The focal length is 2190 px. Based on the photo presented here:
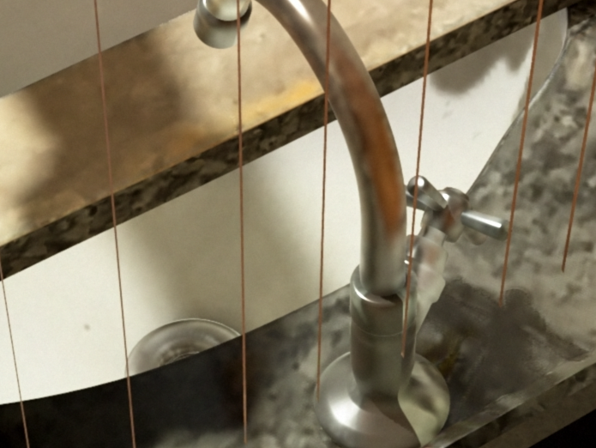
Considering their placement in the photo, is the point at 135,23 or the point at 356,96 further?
the point at 135,23

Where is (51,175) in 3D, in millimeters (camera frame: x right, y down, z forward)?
(-98, -19, 870)

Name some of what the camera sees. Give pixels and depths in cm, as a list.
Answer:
- tap spout [375, 204]: 73.4 cm

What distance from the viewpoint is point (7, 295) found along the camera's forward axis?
105.5 centimetres

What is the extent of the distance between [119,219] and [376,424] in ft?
0.472

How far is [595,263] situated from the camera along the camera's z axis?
0.867 meters

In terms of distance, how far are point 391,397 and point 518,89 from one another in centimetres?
28.2

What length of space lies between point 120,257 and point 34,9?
12.8 cm

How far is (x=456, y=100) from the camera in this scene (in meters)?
1.075

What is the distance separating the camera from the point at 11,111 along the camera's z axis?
89.2 centimetres

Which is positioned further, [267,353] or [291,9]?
[267,353]

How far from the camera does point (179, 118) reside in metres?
0.889

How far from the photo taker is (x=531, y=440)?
83.8 centimetres

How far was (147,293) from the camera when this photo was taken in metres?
1.074

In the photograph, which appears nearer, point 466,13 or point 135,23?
point 466,13

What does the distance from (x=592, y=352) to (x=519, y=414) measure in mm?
41

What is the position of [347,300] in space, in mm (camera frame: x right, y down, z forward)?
(19, 30, 856)

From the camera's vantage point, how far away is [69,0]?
1.064m
